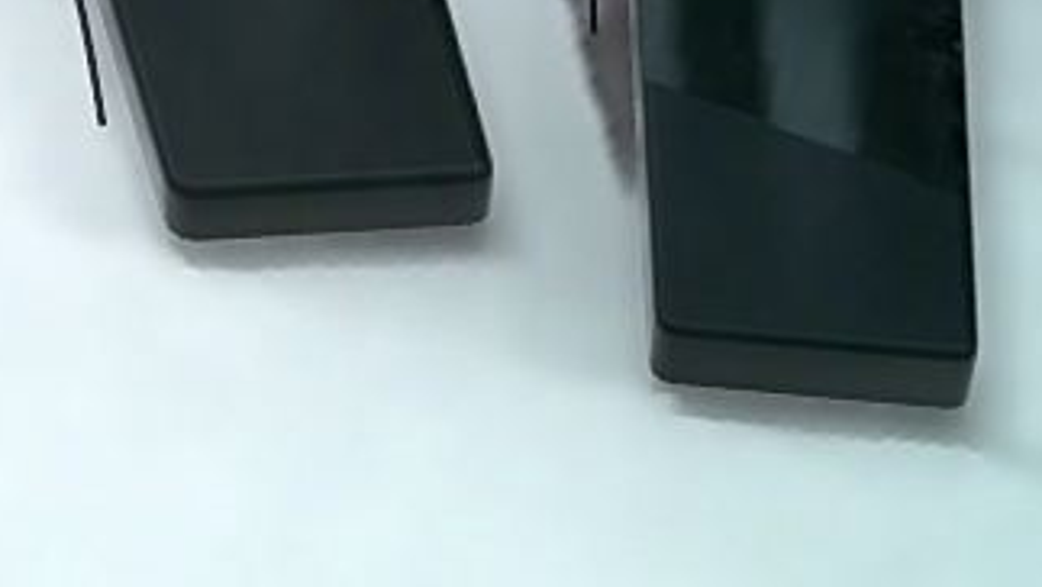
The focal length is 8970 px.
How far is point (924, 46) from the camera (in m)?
3.21
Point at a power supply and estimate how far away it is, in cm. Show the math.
Position in the image: (772, 108)
Opposite edges: (635, 126), (967, 111)
Size in pixels = sqrt((967 - 635)^2 + (126 - 111)^2) = 332 px
True size ≈ 11.8 cm
Depth = focal length * true size / size in pixels = 8970 * 11.8 / 332 = 318.8 cm
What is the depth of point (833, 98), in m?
3.21
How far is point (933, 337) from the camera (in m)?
3.16
